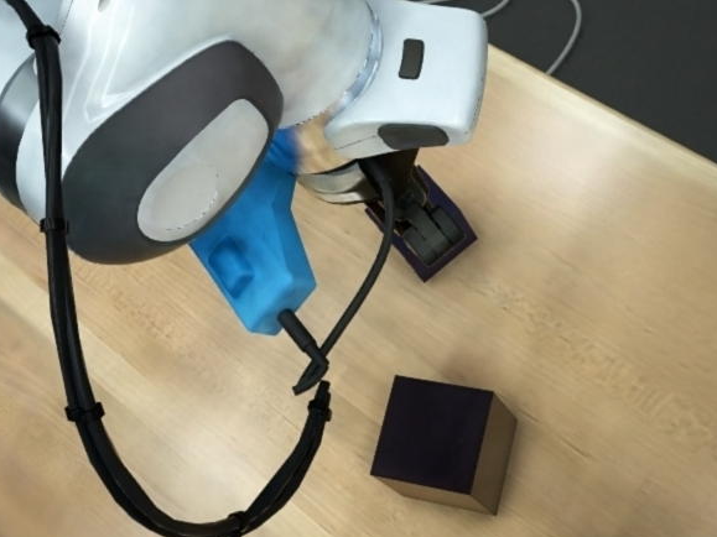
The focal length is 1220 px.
the black cube at 464,463 distance from viewpoint (centimetres): 73.5
estimated depth of the spot at 651,358 (centimetres): 79.1
measured depth of the spot at 552,443 (centimetres): 79.2
straight-line distance the black cube at 464,463 to the spot at 286,489 (centimetres): 22.6
the spot at 105,139/the spot at 419,199 farther from lens: spot at 419,199
